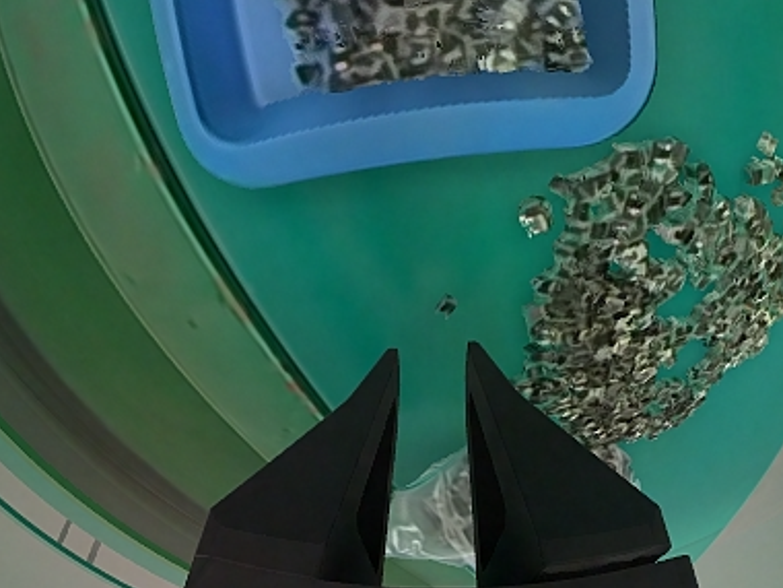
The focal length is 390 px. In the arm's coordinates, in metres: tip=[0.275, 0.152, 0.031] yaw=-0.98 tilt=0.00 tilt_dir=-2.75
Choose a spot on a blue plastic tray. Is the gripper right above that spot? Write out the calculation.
Blue plastic tray: at (221, 79)
Where the gripper would land: (433, 317)
Error right in the image: about -0.054 m
Error up in the image: about 0.082 m
Image right, in the arm's axes = (cos(yaw), sin(yaw)) = (cos(-0.98), sin(-0.98)) = (0.557, -0.830)
Image up, in the arm's axes = (-sin(yaw), cos(yaw)) = (0.830, 0.557)
Move = error right * image right + error up * image up = -0.054 * (0.557, -0.830) + 0.082 * (0.830, 0.557) = (0.038, 0.090) m
Target = tip + move = (0.275, 0.152) + (0.038, 0.090) = (0.313, 0.242) m
Length of the move = sqrt(0.038^2 + 0.090^2) = 0.098 m
Lined up (within 0.02 m)? 0.098 >= 0.02, so no
